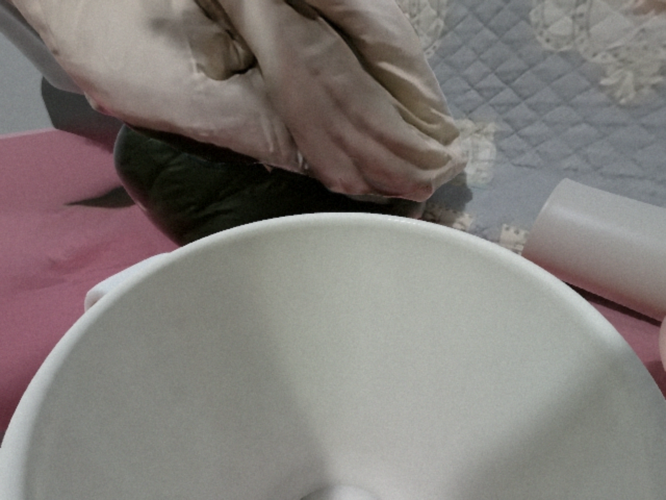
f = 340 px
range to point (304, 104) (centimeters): 27
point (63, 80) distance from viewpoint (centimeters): 48
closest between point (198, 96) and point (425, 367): point (425, 367)
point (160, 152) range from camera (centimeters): 27
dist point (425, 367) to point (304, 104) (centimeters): 24
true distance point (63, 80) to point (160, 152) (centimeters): 36
